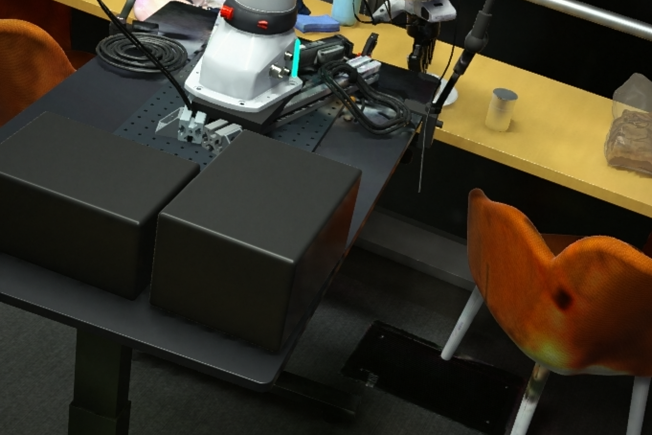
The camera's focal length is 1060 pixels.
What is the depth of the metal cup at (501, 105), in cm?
239.1
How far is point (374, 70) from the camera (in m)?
2.041
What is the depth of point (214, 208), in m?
1.364
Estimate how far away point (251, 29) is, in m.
1.767
